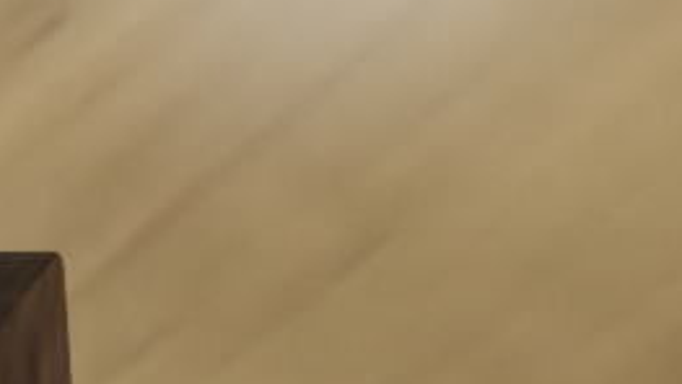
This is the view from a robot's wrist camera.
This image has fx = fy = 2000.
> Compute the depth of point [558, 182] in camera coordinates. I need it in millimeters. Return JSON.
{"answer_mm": 224}
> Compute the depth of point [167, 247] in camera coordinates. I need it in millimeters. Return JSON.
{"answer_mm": 229}
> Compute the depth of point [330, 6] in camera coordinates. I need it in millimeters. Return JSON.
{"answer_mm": 222}
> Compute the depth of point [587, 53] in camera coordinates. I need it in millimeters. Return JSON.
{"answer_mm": 220}
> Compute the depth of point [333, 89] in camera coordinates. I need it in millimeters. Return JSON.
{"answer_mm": 224}
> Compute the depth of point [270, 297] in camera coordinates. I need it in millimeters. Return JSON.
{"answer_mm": 229}
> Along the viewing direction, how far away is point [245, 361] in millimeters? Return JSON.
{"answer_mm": 231}
